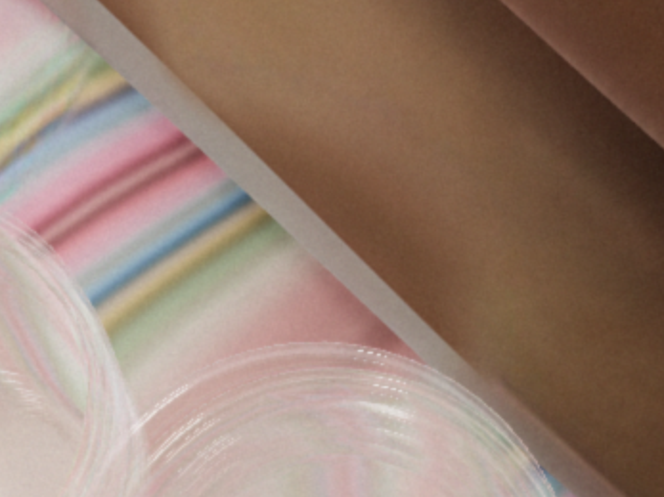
- What's the depth of the spot at (60, 222) in this frame?
- 0.353 metres
- Is the spot at (64, 98) farther from the camera than the spot at (553, 299), or is it the other way around?
- the spot at (64, 98)
- What distance separates the spot at (234, 224) from the spot at (60, 222)?
- 0.052 metres
- If I drew a straight line from the spot at (354, 71) to the spot at (553, 299), how long would it be?
- 0.067 metres
- need distance the spot at (152, 83) to the spot at (64, 98)
- 0.058 metres
- From this vantage point, how far off is the spot at (234, 224)?
- 0.354 metres
